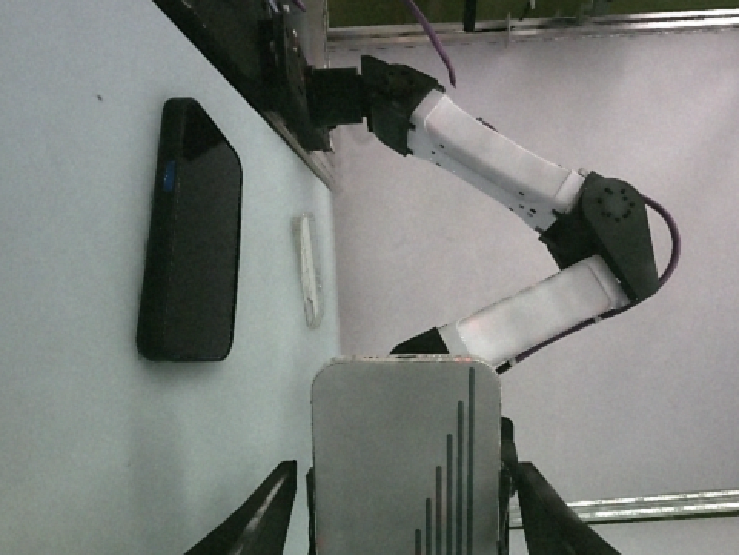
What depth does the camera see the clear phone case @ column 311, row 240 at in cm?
about 50.2 cm
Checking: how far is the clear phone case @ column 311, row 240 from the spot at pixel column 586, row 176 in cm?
about 35.3 cm
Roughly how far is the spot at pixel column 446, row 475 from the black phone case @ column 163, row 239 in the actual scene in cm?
about 17.3 cm
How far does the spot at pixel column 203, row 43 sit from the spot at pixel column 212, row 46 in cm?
about 0.6 cm
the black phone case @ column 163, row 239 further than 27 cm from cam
no
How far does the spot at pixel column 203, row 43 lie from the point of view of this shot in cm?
about 27.2 cm
